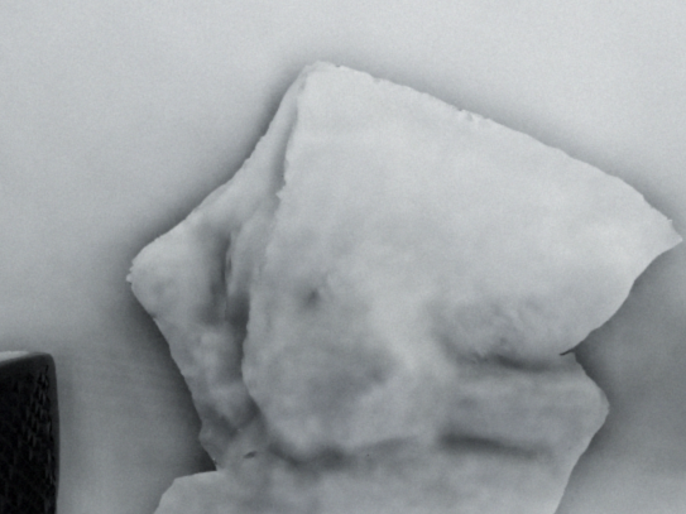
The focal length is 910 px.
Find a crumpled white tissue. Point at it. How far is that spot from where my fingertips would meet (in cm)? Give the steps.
Where the fingertips would meet: at (423, 440), depth ≈ 10.9 cm
Crumpled white tissue: at (343, 317), depth ≈ 9.2 cm
Ahead = object depth - fingertip depth = 9.2 - 10.9 = -1.7 cm
Right of the fingertips ≈ -0.9 cm
Down from the fingertips ≈ -1.4 cm
Distance = √(ahead² + right² + down²) = √((-1.7)² + (-0.9)² + (-1.4)²) = 2.4 cm
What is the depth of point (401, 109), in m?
0.089
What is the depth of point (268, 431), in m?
0.102
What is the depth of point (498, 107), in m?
0.105
